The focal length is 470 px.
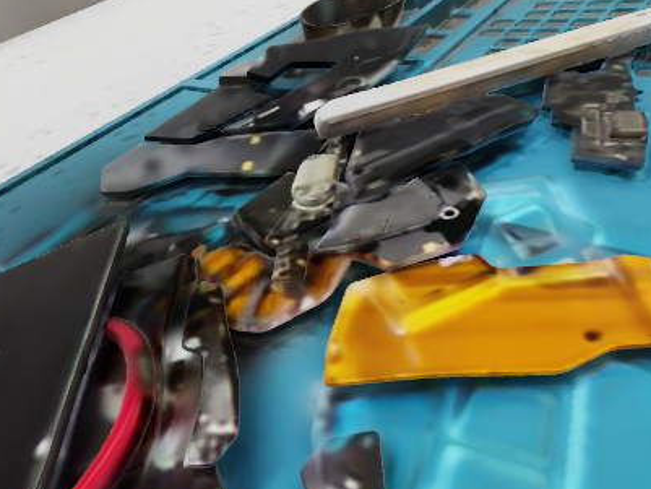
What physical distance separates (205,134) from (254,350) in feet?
0.24

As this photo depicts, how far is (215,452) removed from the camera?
0.05 metres

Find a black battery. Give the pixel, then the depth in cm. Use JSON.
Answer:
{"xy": [23, 324], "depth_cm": 6.9}

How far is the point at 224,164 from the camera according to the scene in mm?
109

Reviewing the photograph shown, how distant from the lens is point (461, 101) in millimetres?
106

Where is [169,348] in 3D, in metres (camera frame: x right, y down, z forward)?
(-0.023, 0.015, 0.067)

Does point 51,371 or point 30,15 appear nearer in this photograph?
point 51,371

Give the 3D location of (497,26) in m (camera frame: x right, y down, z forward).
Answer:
(0.054, -0.070, 0.153)

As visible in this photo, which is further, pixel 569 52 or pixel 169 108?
pixel 169 108

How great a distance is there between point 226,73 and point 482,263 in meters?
0.11

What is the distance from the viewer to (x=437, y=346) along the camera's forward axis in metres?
0.06

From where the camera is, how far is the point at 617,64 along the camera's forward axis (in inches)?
4.39

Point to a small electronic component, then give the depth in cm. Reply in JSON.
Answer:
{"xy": [314, 171], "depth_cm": 8.8}

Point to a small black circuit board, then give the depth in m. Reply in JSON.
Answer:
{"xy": [588, 109], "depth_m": 0.099}

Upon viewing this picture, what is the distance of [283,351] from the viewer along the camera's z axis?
2.77 inches

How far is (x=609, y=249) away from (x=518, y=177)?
2.3cm

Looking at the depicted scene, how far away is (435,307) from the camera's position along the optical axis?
6.8 cm

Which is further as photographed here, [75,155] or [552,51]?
[75,155]

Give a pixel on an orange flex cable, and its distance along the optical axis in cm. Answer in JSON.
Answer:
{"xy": [557, 319], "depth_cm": 6.3}

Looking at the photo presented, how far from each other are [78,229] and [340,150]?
0.206 ft

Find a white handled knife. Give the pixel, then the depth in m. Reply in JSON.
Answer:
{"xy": [650, 31], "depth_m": 0.111}

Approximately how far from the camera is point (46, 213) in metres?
0.12
